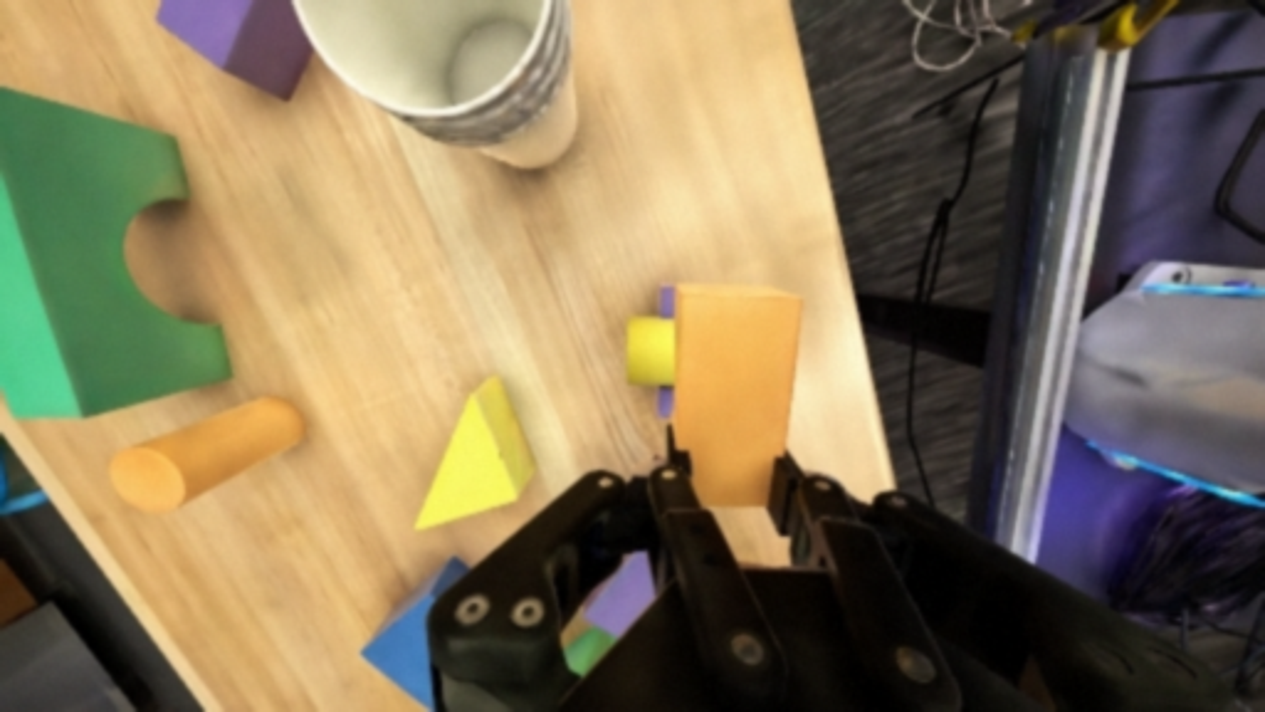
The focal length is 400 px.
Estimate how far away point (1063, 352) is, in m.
0.336
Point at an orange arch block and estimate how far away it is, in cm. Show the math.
Position in the image: (737, 421)
Opposite edges: (730, 506), (739, 284)
Size in the image = sqrt((739 - 730)^2 + (506 - 284)^2) = 222 px
True size: about 7.9 cm
Distance = focal length * true size / size in the image = 400 * 7.9 / 222 = 14.2 cm
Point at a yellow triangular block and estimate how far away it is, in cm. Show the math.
Position in the image: (478, 446)
Opposite edges: (448, 447), (528, 481)
Size in the image = sqrt((528 - 448)^2 + (481 - 447)^2) = 87 px
True size: about 5.4 cm
Distance = focal length * true size / size in the image = 400 * 5.4 / 87 = 24.8 cm
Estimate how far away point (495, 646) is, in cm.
6.6
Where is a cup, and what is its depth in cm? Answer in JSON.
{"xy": [473, 122], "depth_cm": 13.5}
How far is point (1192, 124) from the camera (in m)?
0.320
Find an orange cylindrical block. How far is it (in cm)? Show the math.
Position in the image: (240, 448)
Opposite edges: (197, 423), (220, 484)
Size in the image = sqrt((220 - 197)^2 + (484 - 423)^2) = 65 px
True size: about 3.7 cm
Distance = focal length * true size / size in the image = 400 * 3.7 / 65 = 22.8 cm
